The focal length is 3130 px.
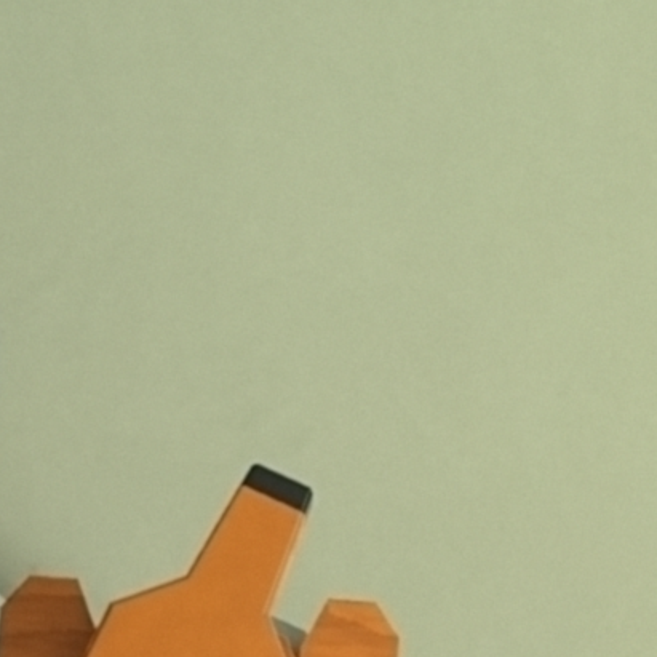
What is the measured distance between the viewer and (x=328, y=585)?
1.791 ft

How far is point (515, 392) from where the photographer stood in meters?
0.56

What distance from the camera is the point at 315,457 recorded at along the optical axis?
55.3 cm

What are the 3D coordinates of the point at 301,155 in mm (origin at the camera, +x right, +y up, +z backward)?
(-5, 31, -569)

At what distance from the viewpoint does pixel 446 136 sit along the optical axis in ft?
1.87

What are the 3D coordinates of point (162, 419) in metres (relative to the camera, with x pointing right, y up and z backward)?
(-0.029, -0.016, -0.554)

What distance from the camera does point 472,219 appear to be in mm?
566

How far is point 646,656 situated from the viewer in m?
0.54

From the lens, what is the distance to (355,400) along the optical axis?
0.56 m

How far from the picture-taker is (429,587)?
546 mm

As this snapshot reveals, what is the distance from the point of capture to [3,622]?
0.36 meters
